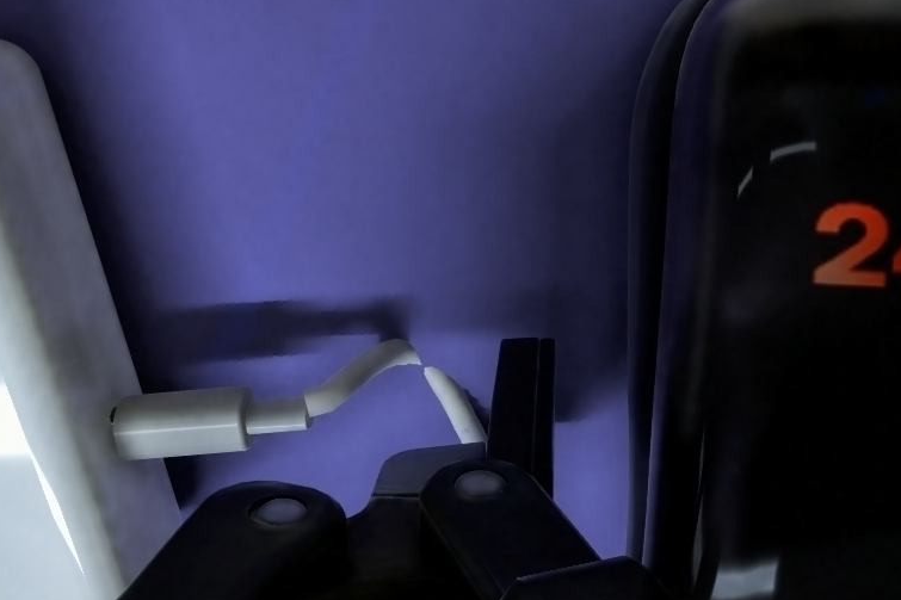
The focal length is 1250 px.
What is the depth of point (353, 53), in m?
0.158
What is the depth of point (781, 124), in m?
0.116
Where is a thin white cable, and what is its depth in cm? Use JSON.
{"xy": [333, 394], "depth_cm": 15.8}
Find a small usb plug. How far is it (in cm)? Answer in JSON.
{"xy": [215, 422], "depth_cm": 15.6}
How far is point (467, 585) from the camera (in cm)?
10.8
